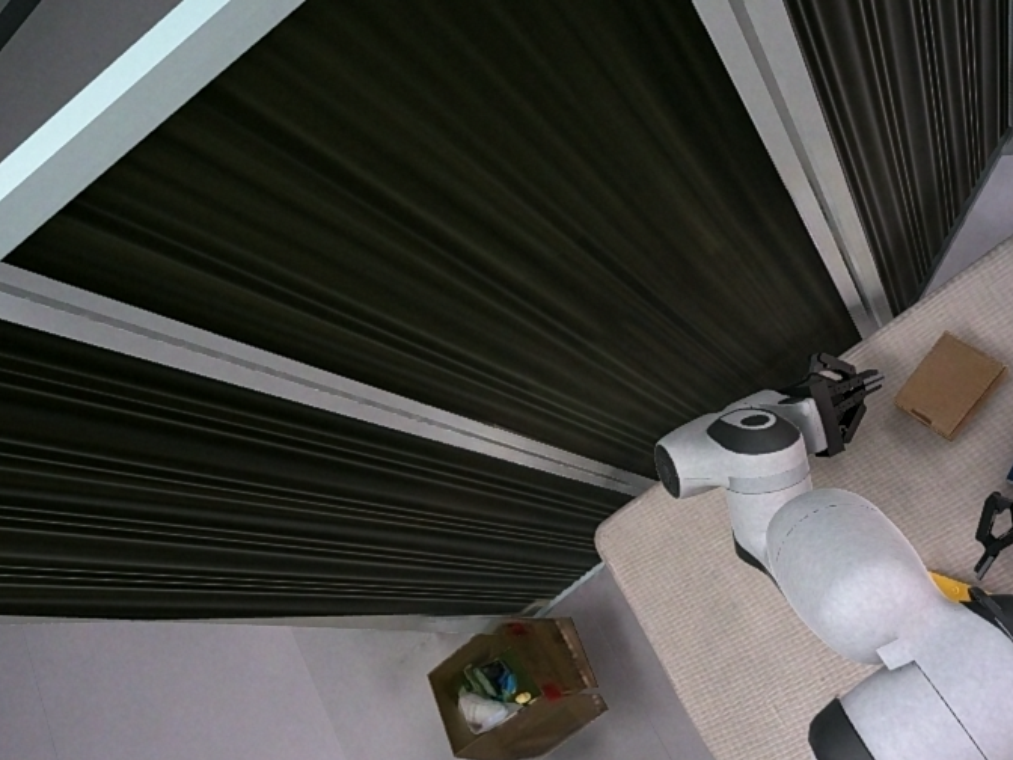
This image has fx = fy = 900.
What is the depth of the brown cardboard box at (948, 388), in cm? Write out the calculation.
True span ~ 11.9 cm
Edge pixels: (922, 424), (979, 348)
Apparent span = sqrt((979 - 922)**2 + (424 - 348)**2) = 95 px
Distance = focal length * true span / apparent span = 900 * 11.9 / 95 = 112.7 cm
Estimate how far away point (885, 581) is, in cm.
67.0
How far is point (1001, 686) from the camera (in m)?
0.624
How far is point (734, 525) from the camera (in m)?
1.036
